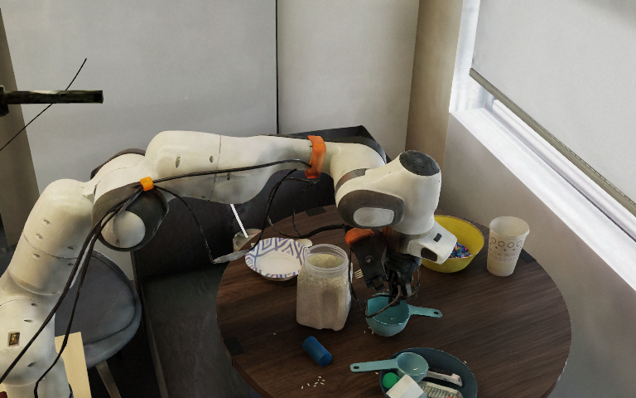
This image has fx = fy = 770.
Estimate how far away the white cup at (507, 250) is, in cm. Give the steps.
Actual span ≈ 13.7 cm
Opposite edges: (506, 276), (509, 216)
Span in pixels = sqrt((509 - 506)^2 + (276 - 216)^2) = 60 px
Depth = focal length * actual span / span in pixels = 770 * 13.7 / 60 = 175.8 cm
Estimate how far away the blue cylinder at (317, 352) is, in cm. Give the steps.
Actual span ≈ 6.6 cm
Opposite edges: (304, 339), (328, 363)
Span in pixels = sqrt((328 - 304)^2 + (363 - 339)^2) = 34 px
Depth = focal length * actual span / span in pixels = 770 * 6.6 / 34 = 149.5 cm
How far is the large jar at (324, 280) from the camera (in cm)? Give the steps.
Actual span ≈ 17.4 cm
Opposite edges: (322, 328), (326, 243)
Span in pixels = sqrt((326 - 322)^2 + (328 - 243)^2) = 85 px
Depth = focal length * actual span / span in pixels = 770 * 17.4 / 85 = 157.6 cm
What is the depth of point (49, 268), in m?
1.260
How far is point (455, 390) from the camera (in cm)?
138.9
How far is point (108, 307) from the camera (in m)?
2.602
